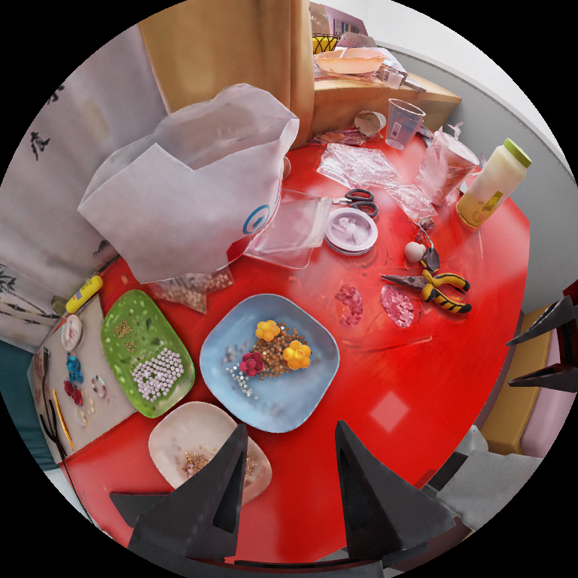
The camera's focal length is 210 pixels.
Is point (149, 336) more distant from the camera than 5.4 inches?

yes

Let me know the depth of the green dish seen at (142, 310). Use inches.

The depth of the green dish seen at (142, 310) is 9.9 inches.

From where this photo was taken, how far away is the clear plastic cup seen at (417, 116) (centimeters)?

The z-distance from the camera to the clear plastic cup seen at (417, 116) is 28.9 centimeters.

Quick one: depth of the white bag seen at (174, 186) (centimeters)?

Relative to the camera, the white bag seen at (174, 186) sits at a depth of 17.0 centimeters.

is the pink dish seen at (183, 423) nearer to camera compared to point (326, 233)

yes

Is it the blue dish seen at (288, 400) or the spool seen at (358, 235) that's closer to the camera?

In the depth comparison of the blue dish seen at (288, 400) and the spool seen at (358, 235), the closer one is the blue dish.

